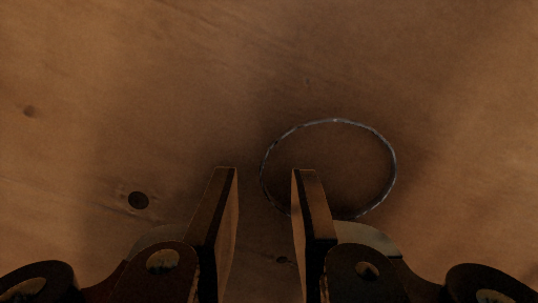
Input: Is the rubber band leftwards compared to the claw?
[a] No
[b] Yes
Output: [a] No
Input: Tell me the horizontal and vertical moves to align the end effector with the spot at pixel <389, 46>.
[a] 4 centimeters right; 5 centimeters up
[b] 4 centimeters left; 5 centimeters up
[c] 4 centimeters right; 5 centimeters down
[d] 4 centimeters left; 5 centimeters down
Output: [a] 4 centimeters right; 5 centimeters up
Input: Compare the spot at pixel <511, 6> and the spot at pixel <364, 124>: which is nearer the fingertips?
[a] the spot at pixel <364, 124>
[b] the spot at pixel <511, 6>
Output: [a] the spot at pixel <364, 124>
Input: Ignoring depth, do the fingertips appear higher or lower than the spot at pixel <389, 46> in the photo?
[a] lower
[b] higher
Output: [a] lower
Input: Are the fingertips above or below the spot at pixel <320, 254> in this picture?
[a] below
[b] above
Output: [b] above
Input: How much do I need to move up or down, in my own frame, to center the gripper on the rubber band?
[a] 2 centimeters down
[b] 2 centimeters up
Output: [b] 2 centimeters up
